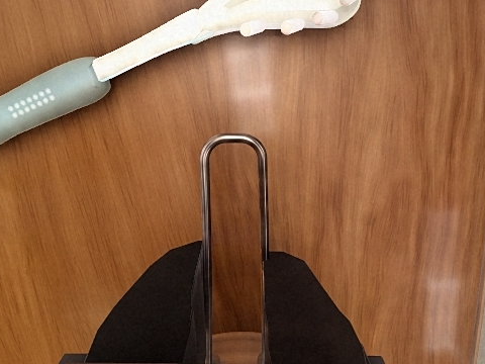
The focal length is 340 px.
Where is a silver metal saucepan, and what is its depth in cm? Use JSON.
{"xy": [237, 346], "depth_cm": 11.6}
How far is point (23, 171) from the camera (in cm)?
13.6
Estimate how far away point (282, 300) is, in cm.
7.1
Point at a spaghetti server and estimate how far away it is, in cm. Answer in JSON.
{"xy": [46, 94], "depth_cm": 11.6}
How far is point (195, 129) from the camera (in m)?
0.132
